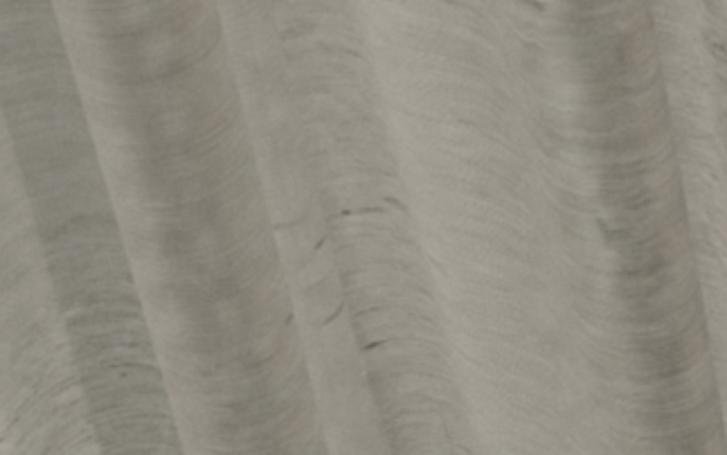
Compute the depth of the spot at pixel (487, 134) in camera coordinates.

That's 1.069 metres.

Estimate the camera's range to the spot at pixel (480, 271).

I'd say 1.127 metres.

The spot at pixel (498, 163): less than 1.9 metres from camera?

yep

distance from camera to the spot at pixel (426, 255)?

It's roughly 1.164 metres from the lens.

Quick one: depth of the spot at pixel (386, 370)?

Its depth is about 1.255 metres.

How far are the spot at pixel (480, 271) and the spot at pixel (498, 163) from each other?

Around 0.070 metres, point to point.

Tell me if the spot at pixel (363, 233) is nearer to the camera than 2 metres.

yep

